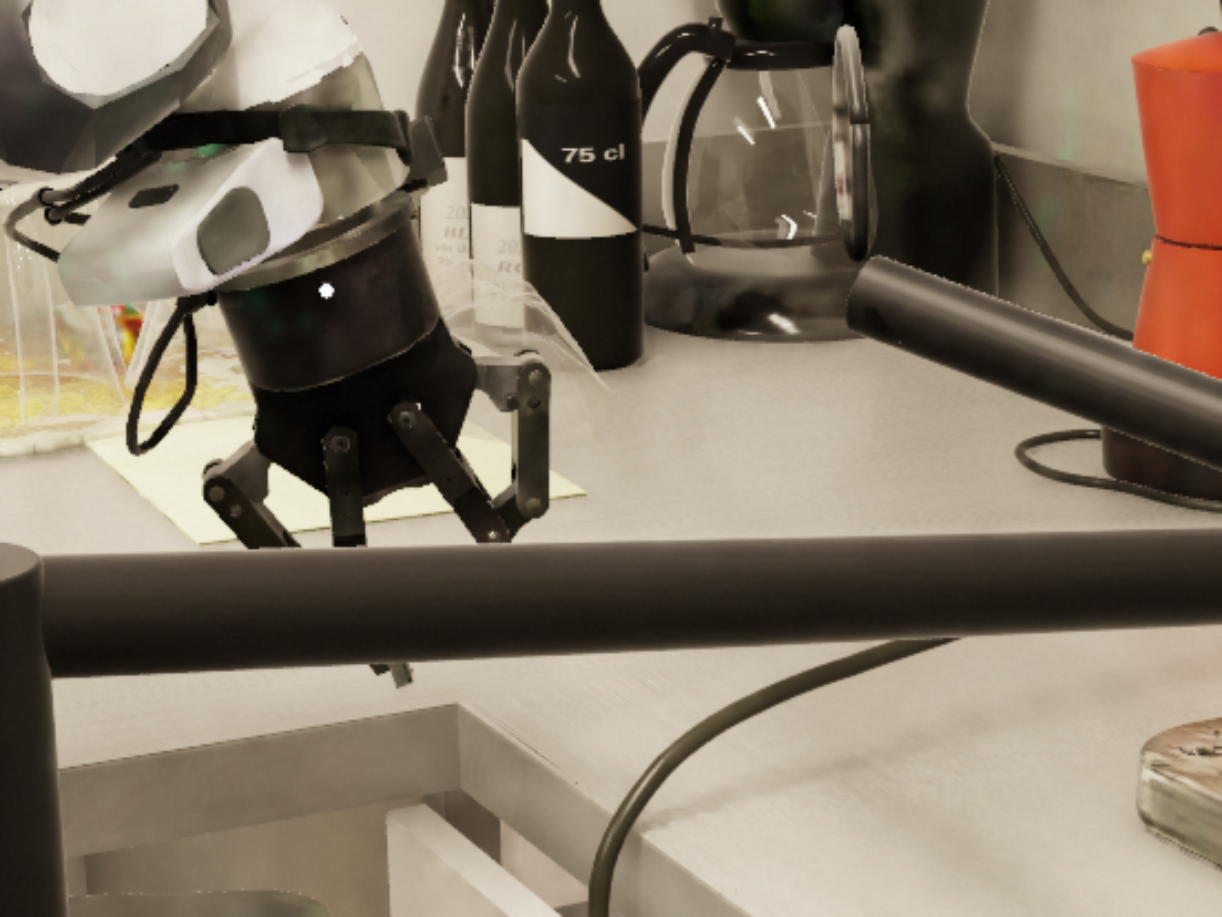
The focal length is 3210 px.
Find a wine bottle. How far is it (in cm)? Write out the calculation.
Location: (603, 246)
Edges: (518, 187), (641, 184)
Apparent size = sqrt((641 - 518)^2 + (187 - 184)^2) = 123 px
Real size ≈ 7.4 cm
Distance = focal length * real size / apparent size = 3210 * 7.4 / 123 = 193.1 cm
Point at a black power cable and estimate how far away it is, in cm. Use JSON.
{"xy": [614, 840], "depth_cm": 119.8}
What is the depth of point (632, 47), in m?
2.178
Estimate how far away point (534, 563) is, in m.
0.608
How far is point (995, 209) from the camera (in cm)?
208.2
